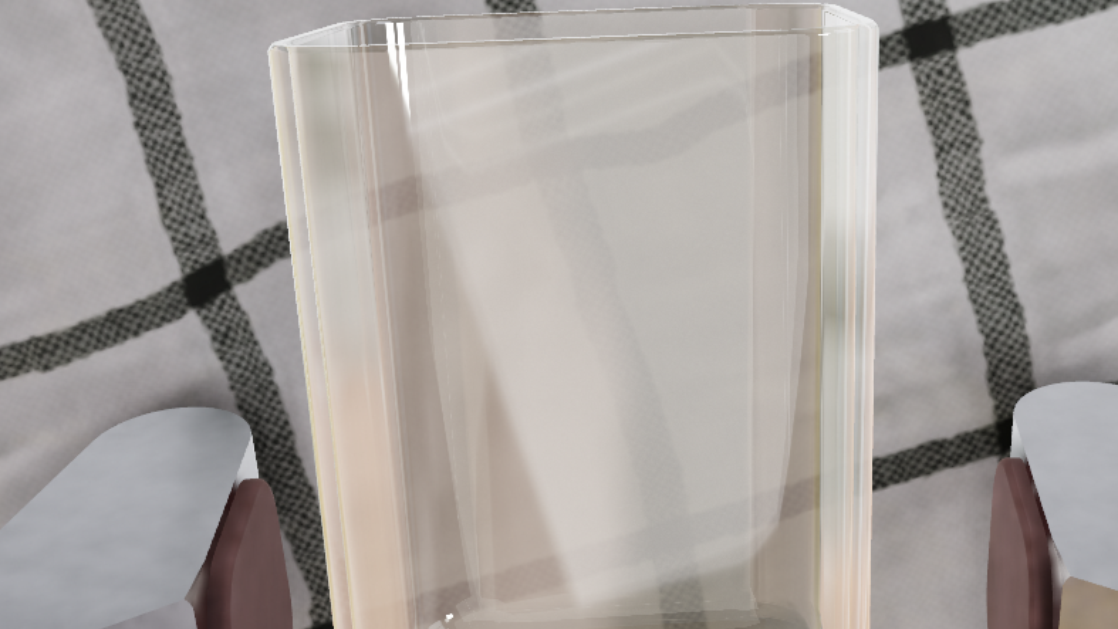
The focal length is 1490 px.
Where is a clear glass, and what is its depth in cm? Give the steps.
Location: (485, 409)
Opposite edges: (312, 440), (872, 419)
Size in pixels = √((872 - 312)² + (440 - 419)²) = 560 px
True size ≈ 6.1 cm
Depth = focal length · true size / size in pixels = 1490 · 6.1 / 560 = 16.2 cm
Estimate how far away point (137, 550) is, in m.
0.169
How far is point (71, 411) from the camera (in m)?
0.218
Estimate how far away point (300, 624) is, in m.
0.226
